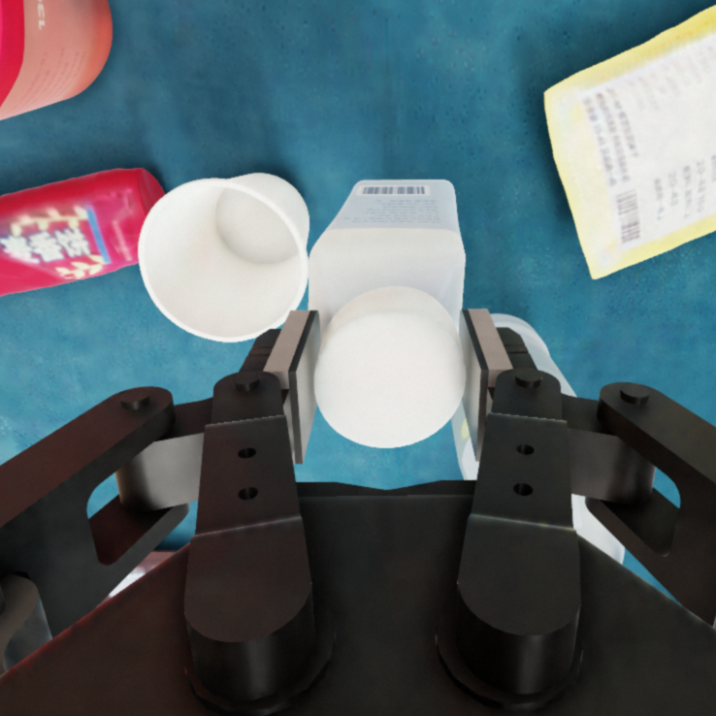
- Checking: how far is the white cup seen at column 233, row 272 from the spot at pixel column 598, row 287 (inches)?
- 8.2 inches.
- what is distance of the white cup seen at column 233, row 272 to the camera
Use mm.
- 328 millimetres.
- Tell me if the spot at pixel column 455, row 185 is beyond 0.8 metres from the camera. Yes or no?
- No.
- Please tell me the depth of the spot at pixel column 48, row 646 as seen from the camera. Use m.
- 0.069 metres.
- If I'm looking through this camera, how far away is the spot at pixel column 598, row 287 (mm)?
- 347 millimetres.
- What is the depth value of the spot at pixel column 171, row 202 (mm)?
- 255 millimetres.
